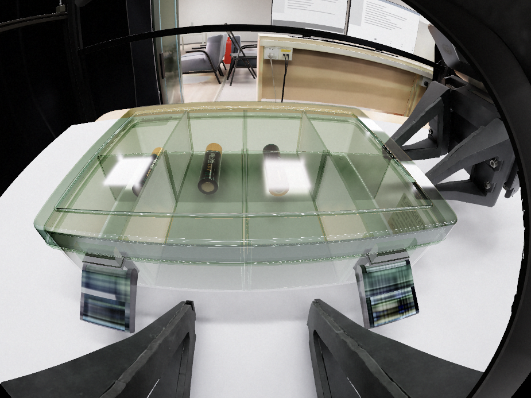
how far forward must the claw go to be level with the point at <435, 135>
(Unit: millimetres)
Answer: 85 millimetres
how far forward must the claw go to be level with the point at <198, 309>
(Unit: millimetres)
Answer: 7 millimetres
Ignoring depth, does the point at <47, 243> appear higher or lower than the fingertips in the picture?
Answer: Higher
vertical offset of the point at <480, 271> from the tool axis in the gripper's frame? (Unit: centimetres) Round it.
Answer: Down 1 centimetre
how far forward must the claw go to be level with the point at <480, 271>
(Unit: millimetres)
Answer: 5 millimetres
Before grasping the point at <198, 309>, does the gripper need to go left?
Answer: Yep
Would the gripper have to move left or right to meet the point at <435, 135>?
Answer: Right
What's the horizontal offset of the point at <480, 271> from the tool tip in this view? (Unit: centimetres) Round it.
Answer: Right 16 centimetres
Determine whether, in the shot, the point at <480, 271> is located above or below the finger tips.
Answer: Above
